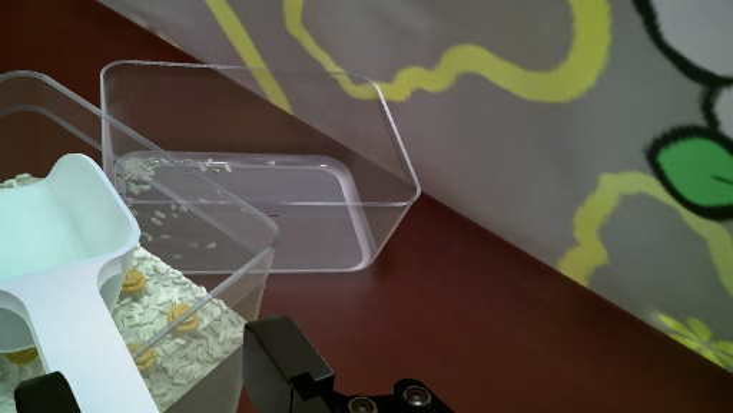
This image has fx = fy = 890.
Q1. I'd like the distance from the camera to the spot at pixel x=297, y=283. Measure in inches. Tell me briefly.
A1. About 16.5 inches from the camera.

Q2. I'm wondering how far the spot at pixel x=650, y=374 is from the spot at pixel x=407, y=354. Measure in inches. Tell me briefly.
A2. Best guess: 4.7 inches.

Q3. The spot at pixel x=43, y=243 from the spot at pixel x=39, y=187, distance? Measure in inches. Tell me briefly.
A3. ~1.1 inches

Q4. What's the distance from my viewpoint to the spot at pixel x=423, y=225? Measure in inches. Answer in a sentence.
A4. I'd estimate 18.6 inches.

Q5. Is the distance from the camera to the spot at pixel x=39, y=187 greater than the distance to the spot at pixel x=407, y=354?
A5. No

